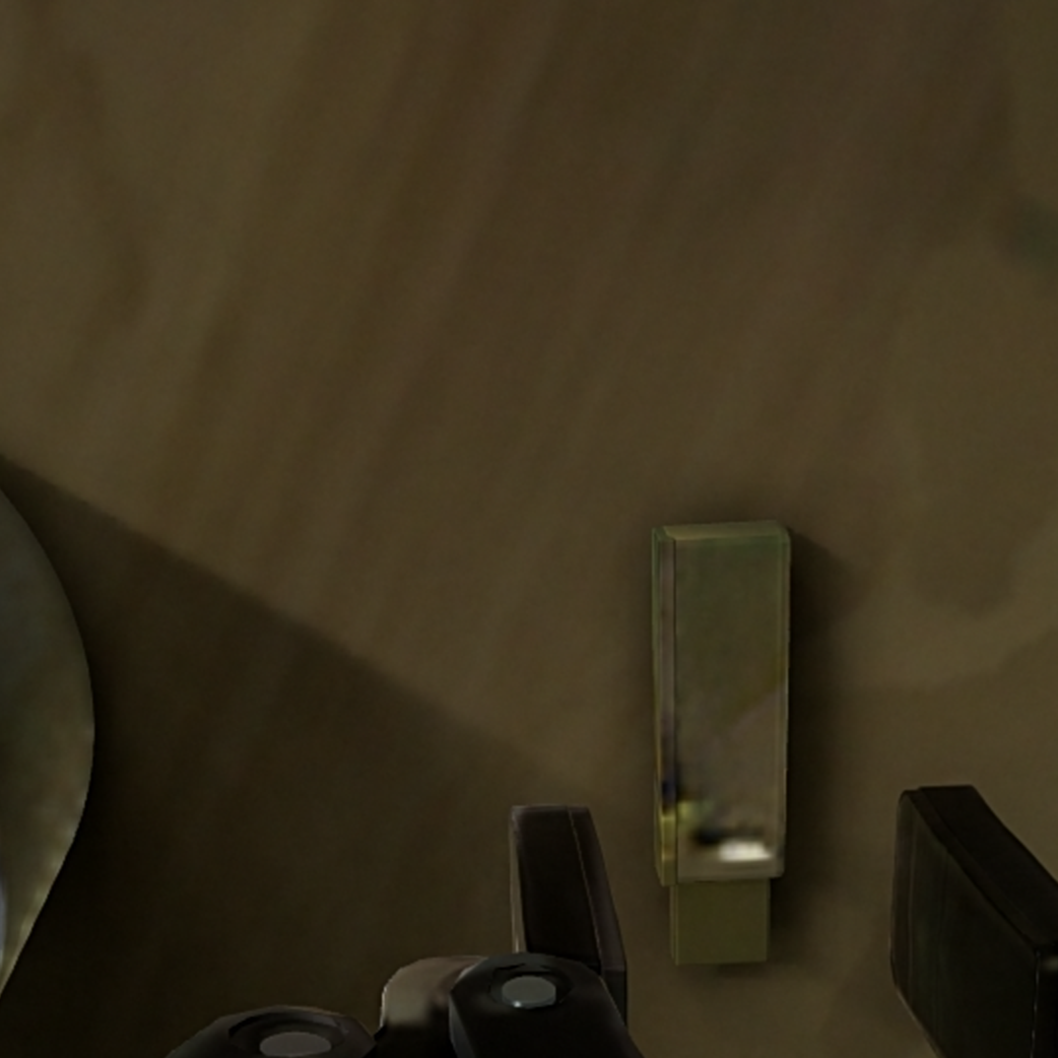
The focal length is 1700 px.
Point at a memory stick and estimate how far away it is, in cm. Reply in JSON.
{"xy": [722, 749], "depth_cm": 20.4}
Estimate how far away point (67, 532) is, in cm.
20.0
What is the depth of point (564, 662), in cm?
20.7
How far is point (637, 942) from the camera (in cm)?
22.1
